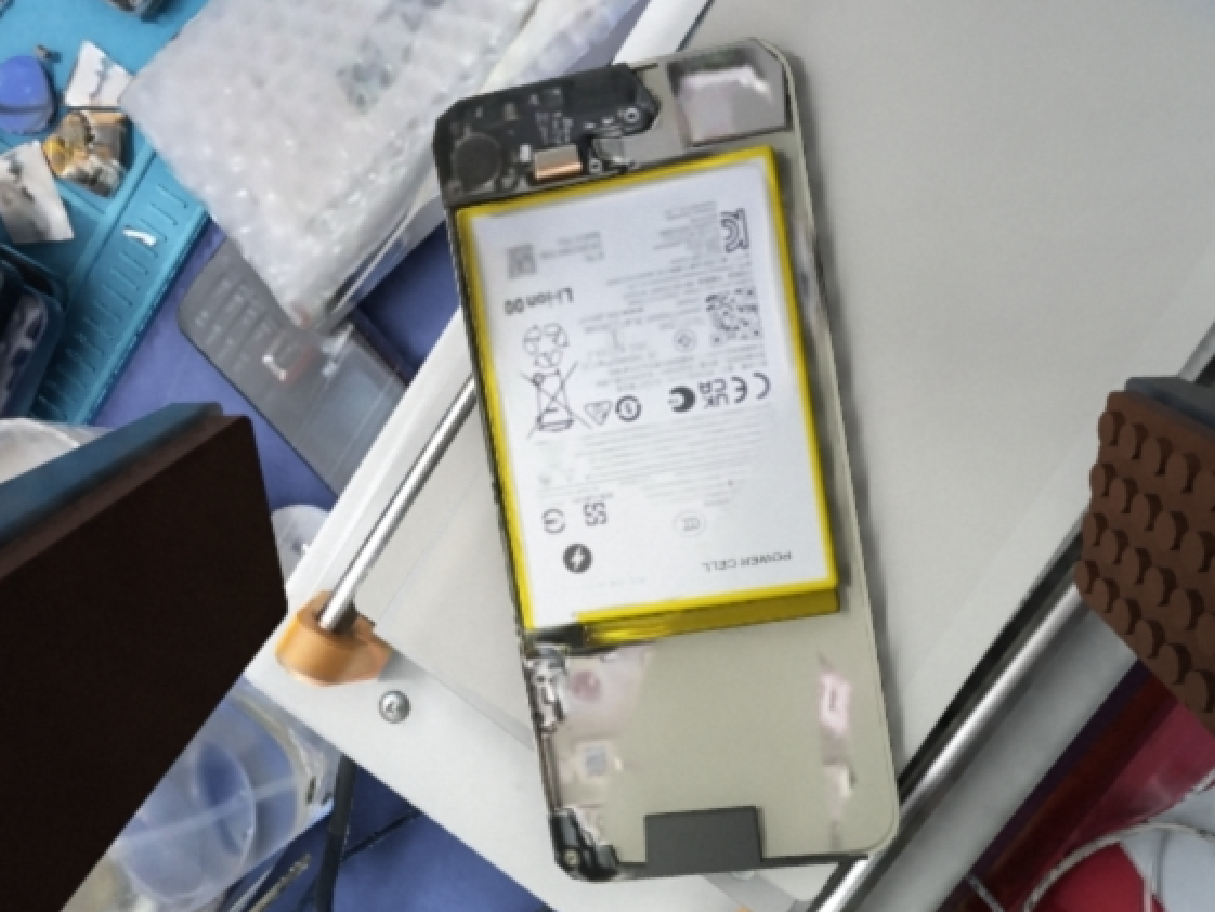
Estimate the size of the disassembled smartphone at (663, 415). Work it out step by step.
Real span ≈ 16.8 cm
Endpoints: (605, 65), (739, 870)
Span in pixels = √((739 - 605)² + (870 - 65)²) = 816 px
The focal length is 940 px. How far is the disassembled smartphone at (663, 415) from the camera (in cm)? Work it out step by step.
Distance = focal length · real span / span in pixels = 940 · 16.8 / 816 = 19.4 cm
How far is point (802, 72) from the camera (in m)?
0.187
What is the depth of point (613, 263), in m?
0.189
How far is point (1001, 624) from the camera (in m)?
0.191
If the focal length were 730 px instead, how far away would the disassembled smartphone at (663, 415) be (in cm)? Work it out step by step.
Distance = focal length · real span / span in pixels = 730 · 16.8 / 816 = 15.0 cm
